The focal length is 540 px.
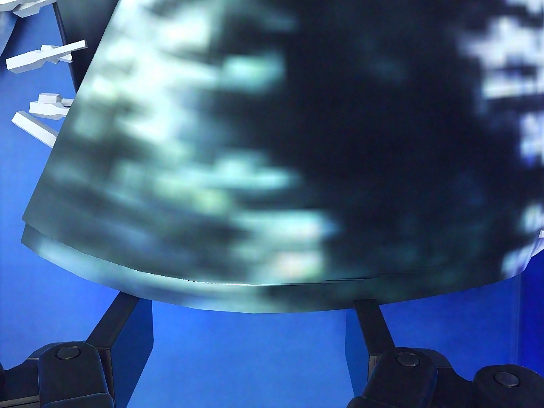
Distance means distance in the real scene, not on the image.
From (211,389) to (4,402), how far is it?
0.469 feet

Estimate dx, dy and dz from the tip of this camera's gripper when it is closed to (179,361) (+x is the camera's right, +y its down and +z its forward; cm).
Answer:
(-3.4, 3.8, 7.6)

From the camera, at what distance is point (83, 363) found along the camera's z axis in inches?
4.31

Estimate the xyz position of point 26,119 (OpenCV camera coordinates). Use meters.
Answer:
(-0.068, -0.023, 0.150)

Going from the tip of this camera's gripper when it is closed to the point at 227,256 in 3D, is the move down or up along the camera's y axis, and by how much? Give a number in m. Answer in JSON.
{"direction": "up", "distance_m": 0.018}

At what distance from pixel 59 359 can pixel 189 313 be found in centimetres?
12.8

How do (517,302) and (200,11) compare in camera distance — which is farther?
(517,302)

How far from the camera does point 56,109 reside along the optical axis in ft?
0.48

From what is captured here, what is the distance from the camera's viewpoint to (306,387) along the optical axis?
24.0 centimetres

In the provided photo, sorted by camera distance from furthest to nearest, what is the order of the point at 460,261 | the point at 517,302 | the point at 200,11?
the point at 517,302 > the point at 460,261 > the point at 200,11

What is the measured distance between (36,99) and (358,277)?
16.4 centimetres

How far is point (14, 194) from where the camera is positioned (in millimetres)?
234

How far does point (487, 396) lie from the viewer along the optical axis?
0.338 feet

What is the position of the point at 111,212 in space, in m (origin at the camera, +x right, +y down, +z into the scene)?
(-0.039, 0.002, 0.133)

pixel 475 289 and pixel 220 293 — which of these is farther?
pixel 475 289

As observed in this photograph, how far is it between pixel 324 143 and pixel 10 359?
18.8 centimetres

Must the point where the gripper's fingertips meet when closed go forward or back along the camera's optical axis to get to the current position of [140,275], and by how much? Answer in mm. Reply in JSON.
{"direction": "back", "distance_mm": 22}

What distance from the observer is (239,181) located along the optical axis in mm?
131

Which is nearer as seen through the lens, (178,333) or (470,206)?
(470,206)

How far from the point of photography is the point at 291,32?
127 millimetres

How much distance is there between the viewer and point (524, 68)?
0.466 ft

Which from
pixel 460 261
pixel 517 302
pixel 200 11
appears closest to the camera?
pixel 200 11

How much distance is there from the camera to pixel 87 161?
0.13 meters

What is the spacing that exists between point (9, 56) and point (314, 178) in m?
0.16

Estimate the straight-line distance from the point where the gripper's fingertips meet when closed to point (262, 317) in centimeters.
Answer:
7.6

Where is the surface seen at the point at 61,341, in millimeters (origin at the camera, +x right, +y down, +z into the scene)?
(-93, 60, 240)
